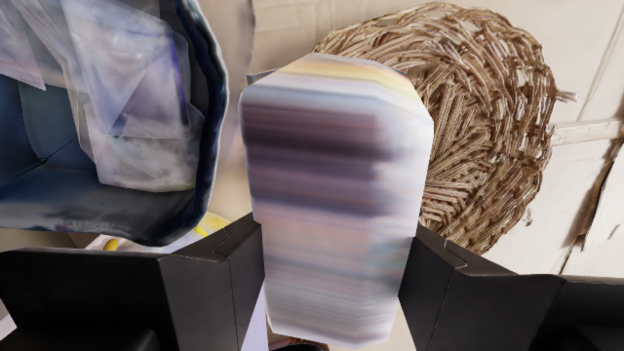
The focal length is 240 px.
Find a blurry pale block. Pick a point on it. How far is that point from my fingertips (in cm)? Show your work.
Where the fingertips would meet: at (326, 215), depth ≈ 11.2 cm
Blurry pale block: at (354, 144), depth ≈ 6.4 cm
Ahead = object depth − fingertip depth = 6.4 − 11.2 = -4.8 cm
Right of the fingertips ≈ 0.5 cm
Down from the fingertips ≈ -2.7 cm
Straight-line distance = √(ahead² + right² + down²) = √((-4.8)² + 0.5² + (-2.7)²) = 5.5 cm
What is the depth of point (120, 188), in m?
0.282
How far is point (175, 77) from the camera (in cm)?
21.4
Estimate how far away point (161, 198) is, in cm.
28.5
